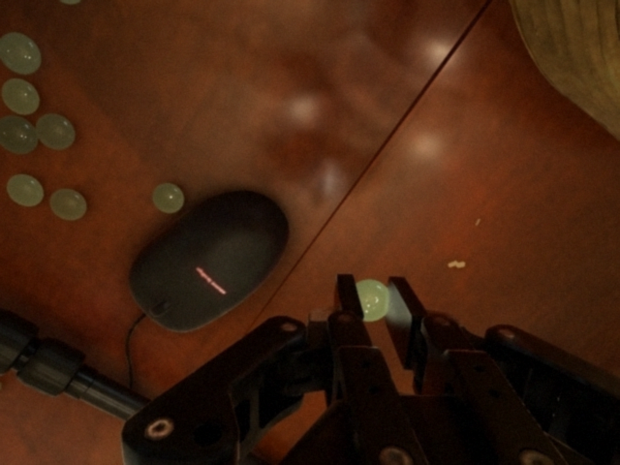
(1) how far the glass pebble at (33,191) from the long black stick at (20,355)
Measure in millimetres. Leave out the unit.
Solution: 97
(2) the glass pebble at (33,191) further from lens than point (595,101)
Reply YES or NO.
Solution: YES
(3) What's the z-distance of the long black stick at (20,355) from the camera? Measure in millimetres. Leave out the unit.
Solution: 232
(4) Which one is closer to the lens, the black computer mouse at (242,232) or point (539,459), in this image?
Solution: point (539,459)
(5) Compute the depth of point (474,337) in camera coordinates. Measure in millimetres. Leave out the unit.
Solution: 128
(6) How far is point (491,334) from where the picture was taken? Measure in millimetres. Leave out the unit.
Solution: 120
